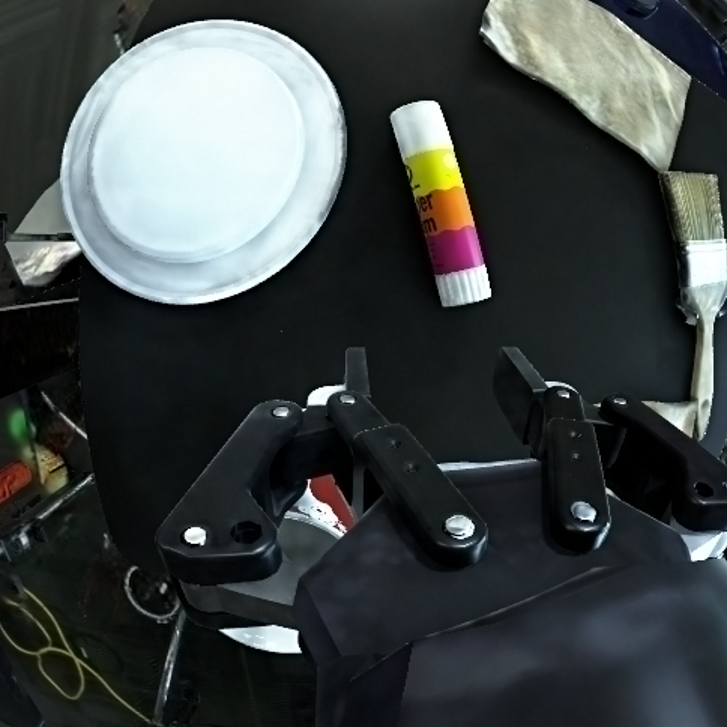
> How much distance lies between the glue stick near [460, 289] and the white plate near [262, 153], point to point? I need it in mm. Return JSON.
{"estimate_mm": 136}
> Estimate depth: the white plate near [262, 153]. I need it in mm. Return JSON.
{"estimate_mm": 228}
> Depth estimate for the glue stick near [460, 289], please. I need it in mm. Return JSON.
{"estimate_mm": 234}
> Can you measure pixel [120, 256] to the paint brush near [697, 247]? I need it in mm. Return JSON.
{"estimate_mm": 397}
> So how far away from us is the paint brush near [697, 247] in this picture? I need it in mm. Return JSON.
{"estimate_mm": 248}
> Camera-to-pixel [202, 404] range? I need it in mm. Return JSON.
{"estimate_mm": 269}
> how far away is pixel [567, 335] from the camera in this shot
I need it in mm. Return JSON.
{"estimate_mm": 272}
